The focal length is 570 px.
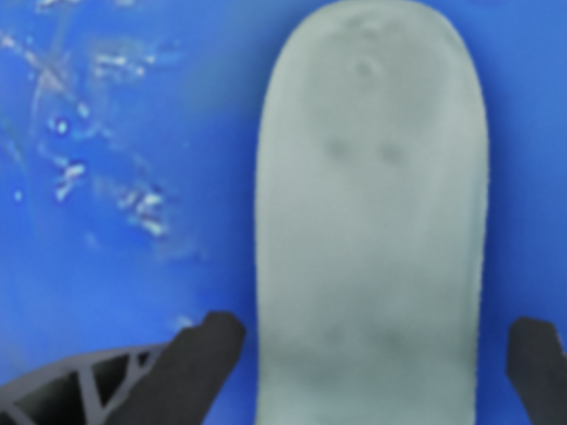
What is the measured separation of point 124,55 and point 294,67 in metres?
0.06

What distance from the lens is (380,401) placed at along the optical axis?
123mm

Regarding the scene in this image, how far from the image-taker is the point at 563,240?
12.6 centimetres

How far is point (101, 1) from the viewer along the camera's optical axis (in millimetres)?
155

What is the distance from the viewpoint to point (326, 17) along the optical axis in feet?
0.43

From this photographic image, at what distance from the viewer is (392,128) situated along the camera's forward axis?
0.12 meters

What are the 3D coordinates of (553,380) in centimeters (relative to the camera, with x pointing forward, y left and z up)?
(9.2, -4.7, -3.2)

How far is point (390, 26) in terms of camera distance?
12.9cm

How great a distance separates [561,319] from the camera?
12.7 cm

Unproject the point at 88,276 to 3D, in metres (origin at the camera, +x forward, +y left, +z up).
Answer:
(0.155, 0.056, -0.019)

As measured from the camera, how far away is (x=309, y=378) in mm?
124

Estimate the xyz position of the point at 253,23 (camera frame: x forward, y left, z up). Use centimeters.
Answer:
(14.4, 0.9, 4.9)

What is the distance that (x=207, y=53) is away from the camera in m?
0.15
